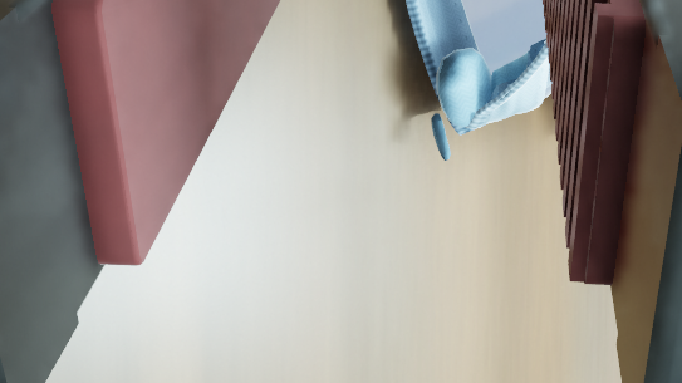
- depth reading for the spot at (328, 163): 178 millimetres.
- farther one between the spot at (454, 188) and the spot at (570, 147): The spot at (454, 188).
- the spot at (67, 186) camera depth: 69 millimetres.
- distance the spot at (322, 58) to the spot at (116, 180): 107 millimetres.
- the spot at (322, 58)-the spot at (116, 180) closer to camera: The spot at (116, 180).
